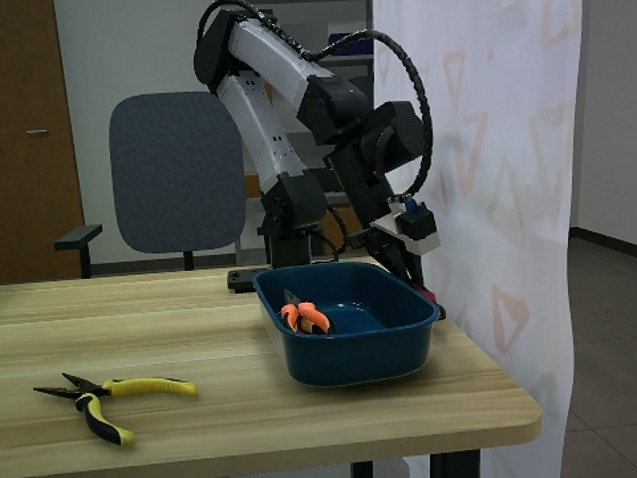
### What depth would a depth sensor at the camera report for the dark blue storage box @ column 365, row 315? Round it.
68 cm

### How far does the surface at column 621, row 357 lie from the point of view of this shot? Round it.
220 cm

### How far is the dark blue storage box @ column 365, row 315 away from the surface at column 185, row 456? Round it.
32 cm

### Give the depth of the surface at column 185, row 456 relative to the camera. Round it.
41 cm

### For the surface at column 400, row 52 and the surface at column 631, row 397, which is farther from the camera?
the surface at column 631, row 397

### How far is the surface at column 275, row 383 from where the picture was taken? Round it.
52 cm

